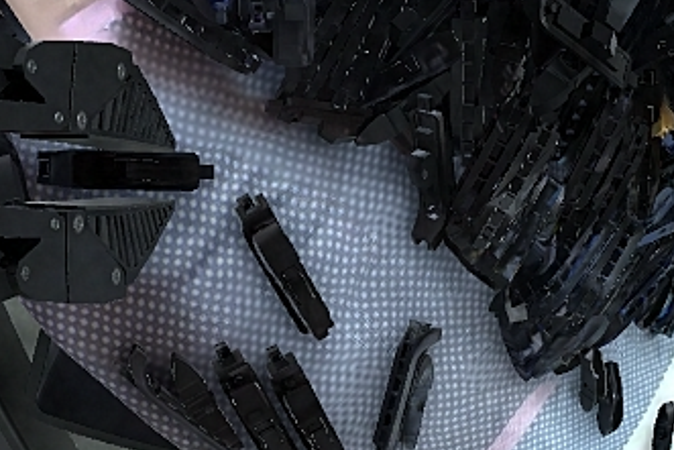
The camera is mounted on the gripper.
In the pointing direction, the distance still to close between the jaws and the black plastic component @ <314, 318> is 4.1 cm.
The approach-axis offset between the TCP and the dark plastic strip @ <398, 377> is 6.9 cm.
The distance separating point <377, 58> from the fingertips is 10.9 cm.
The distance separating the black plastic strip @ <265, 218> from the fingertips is 6.0 cm.
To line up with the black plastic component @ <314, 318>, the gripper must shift right.
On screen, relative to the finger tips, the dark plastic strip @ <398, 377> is lower.
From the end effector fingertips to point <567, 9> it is 18.1 cm.
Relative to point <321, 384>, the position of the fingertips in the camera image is higher.
